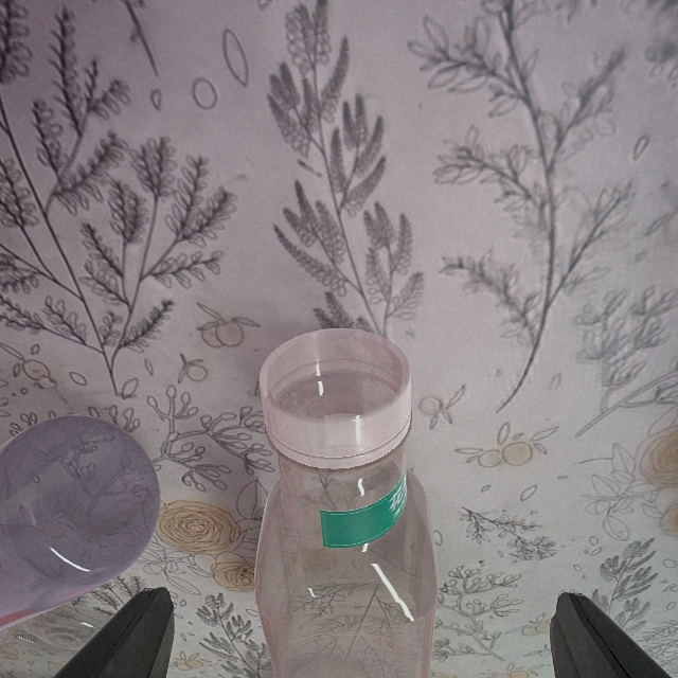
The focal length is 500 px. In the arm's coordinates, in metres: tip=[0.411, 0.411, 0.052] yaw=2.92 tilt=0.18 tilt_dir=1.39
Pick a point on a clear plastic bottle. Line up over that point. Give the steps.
Clear plastic bottle: at (316, 541)
Going straight down, the gripper lands at: (358, 465)
Gap right in the image ≈ -0.012 m
Gap up in the image ≈ -0.033 m
Image right, in the arm's axes = (cos(yaw), sin(yaw)) = (cos(2.92), sin(2.92)) = (-0.976, 0.220)
Image up, in the arm's axes = (-sin(yaw), cos(yaw)) = (-0.220, -0.976)
Move = gap right · image right + gap up · image up = -0.012 · (-0.976, 0.220) + (-0.033) · (-0.220, -0.976) = (0.019, 0.030) m
Target = tip + move = (0.411, 0.411) + (0.019, 0.030) = (0.430, 0.441) m
Distance to move = √(0.019² + 0.030²) = 0.036 m
Already lined up (within 0.02 m)? 0.036 ≥ 0.02, so no
